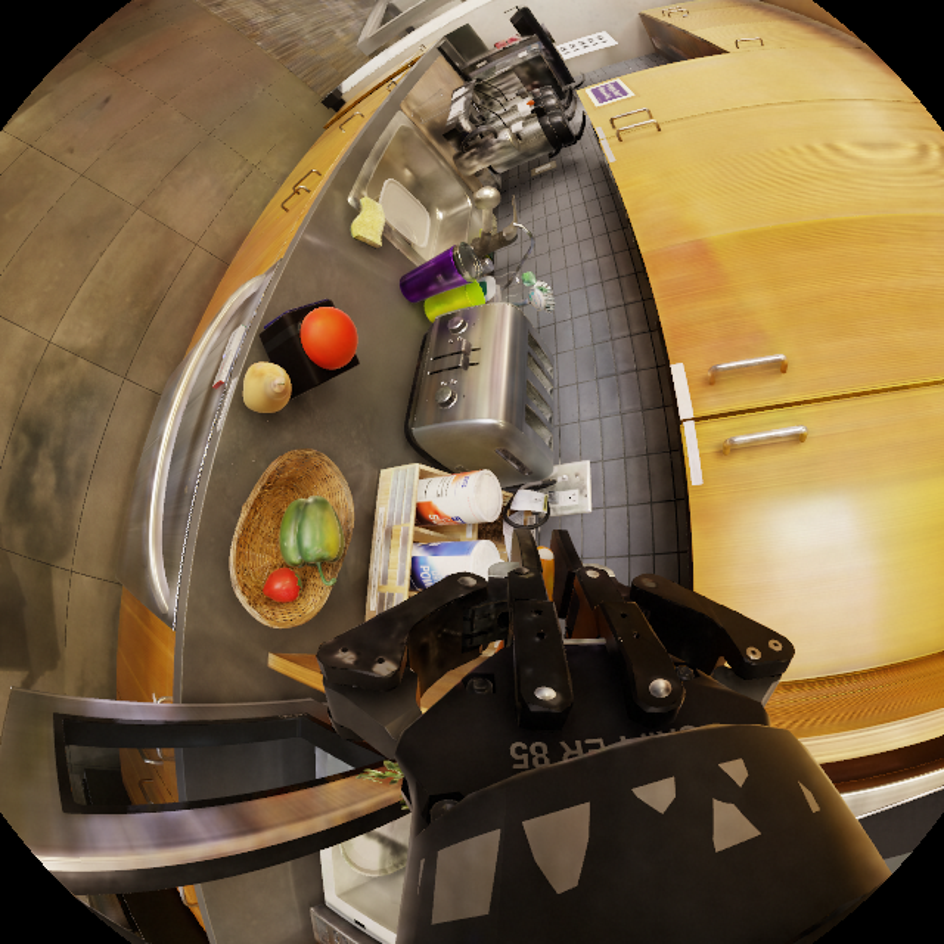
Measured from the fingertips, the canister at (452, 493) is 15.9 inches away.
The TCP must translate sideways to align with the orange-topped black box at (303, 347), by 9.8 inches to the left.
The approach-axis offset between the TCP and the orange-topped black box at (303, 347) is 12.9 inches.
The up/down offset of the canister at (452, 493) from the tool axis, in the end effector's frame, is 3.8 inches down.
